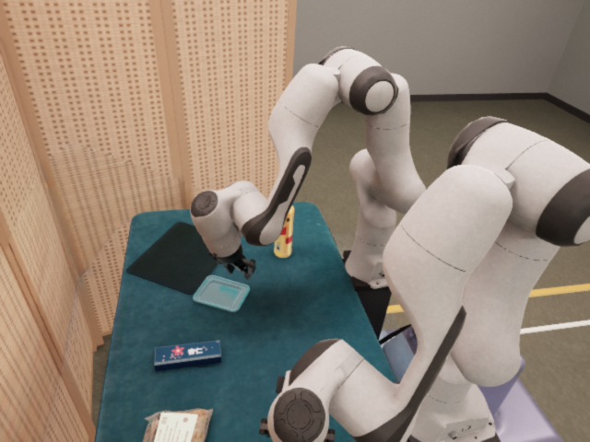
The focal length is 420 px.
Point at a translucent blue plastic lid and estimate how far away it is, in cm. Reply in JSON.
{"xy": [209, 289], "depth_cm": 127.6}
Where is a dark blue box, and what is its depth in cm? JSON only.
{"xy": [202, 357], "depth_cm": 105.5}
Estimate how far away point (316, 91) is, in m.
0.885
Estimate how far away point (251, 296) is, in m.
1.265
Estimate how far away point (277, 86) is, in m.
1.670
